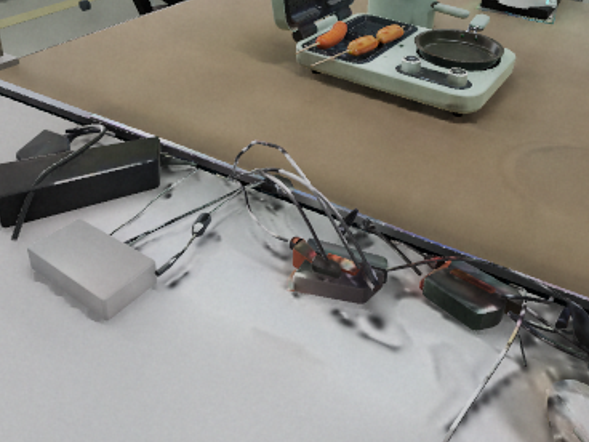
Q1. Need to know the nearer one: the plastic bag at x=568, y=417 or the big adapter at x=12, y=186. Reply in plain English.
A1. Looking at the plastic bag at x=568, y=417 and the big adapter at x=12, y=186, the camera sits closer to the plastic bag.

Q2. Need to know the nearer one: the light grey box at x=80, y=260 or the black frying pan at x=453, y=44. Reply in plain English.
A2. Looking at the light grey box at x=80, y=260 and the black frying pan at x=453, y=44, the camera sits closer to the light grey box.

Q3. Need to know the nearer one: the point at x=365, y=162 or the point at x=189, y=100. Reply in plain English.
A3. Looking at the point at x=365, y=162 and the point at x=189, y=100, the camera sits closer to the point at x=365, y=162.

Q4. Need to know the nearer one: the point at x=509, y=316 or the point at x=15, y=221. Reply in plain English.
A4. Looking at the point at x=509, y=316 and the point at x=15, y=221, the camera sits closer to the point at x=509, y=316.

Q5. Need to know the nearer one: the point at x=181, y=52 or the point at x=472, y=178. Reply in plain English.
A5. Looking at the point at x=181, y=52 and the point at x=472, y=178, the camera sits closer to the point at x=472, y=178.

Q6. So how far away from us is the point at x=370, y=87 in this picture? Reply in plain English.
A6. Along the camera's viewing axis, the point at x=370, y=87 is 1.015 m out.

